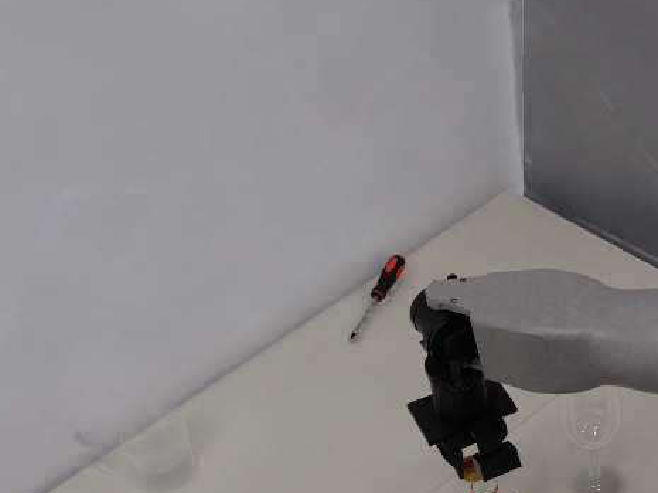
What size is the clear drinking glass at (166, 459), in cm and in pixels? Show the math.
Physical span: about 10.9 cm
Endpoints: (143, 412), (179, 485)
Span in the image = sqrt((179 - 143)^2 + (485 - 412)^2) = 81 px
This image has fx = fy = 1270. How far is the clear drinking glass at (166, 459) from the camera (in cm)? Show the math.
Distance = focal length * physical span / span in the image = 1270 * 10.9 / 81 = 170.9 cm
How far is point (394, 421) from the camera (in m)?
1.744
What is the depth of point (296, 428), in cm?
175.4
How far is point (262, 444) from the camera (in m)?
1.738
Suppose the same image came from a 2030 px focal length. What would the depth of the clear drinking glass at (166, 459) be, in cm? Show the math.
Distance = focal length * physical span / span in the image = 2030 * 10.9 / 81 = 273.2 cm
